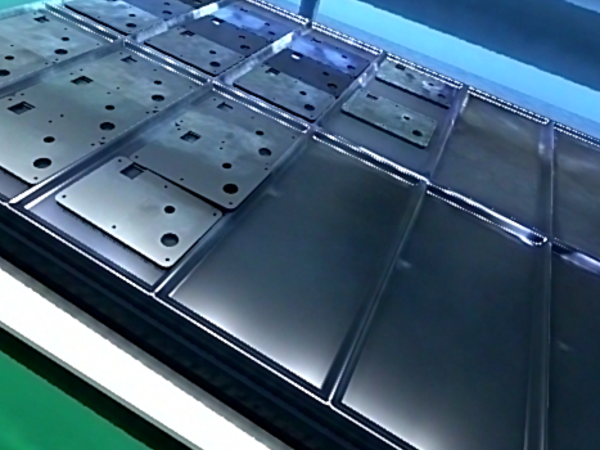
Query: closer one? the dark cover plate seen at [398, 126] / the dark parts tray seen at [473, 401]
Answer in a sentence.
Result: The dark parts tray is in front.
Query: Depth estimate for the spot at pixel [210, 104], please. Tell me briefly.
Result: 266mm from the camera.
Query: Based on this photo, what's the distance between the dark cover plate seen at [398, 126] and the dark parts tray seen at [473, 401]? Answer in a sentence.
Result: I'd say 203mm.
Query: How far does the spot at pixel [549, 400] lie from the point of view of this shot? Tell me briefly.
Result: 177mm or so.
